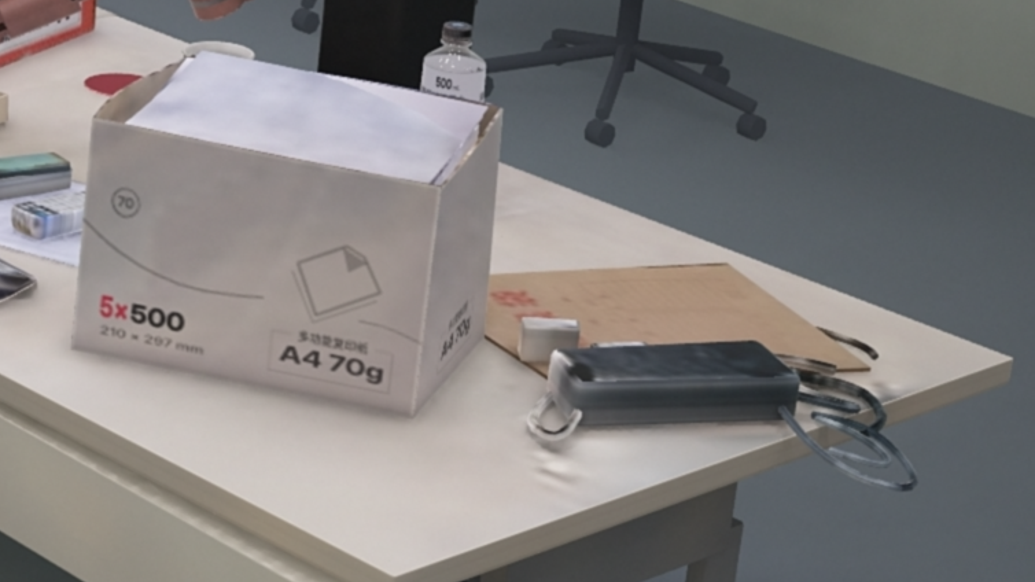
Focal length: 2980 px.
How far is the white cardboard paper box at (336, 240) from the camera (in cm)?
275.5
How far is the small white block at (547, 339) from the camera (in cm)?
277.8
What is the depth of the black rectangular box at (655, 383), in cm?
266.3
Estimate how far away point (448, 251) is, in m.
2.60
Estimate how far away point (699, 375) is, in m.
2.65
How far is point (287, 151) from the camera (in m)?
2.63
